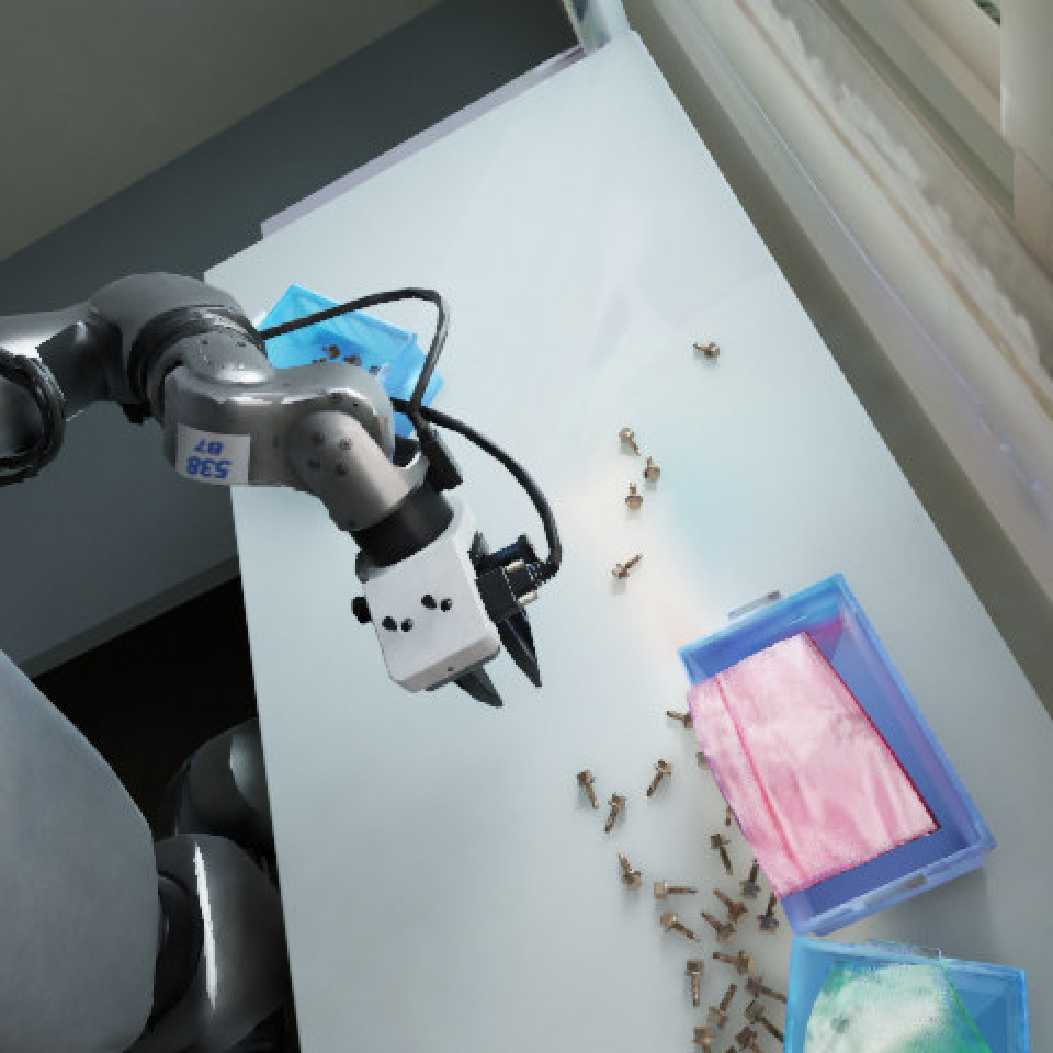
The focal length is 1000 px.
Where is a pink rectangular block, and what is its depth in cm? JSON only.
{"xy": [784, 714], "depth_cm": 46.4}
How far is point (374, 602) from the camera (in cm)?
45.5
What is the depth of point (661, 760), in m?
0.532
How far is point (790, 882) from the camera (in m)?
0.432
